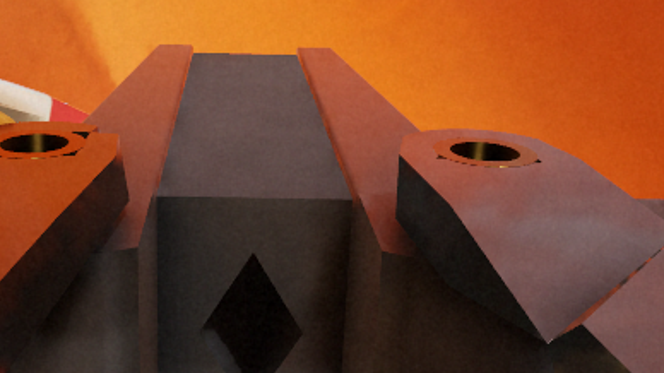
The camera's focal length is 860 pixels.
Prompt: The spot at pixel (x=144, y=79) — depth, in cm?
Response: ~8.9 cm

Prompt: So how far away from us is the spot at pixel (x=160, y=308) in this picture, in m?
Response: ~0.061 m

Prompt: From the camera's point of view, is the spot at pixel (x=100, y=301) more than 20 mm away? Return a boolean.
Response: true

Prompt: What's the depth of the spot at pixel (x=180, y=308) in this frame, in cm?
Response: ~6.1 cm

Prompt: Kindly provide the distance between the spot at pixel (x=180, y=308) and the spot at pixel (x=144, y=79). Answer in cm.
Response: ~3.6 cm

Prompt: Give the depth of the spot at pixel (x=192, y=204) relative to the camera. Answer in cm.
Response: ~5.9 cm

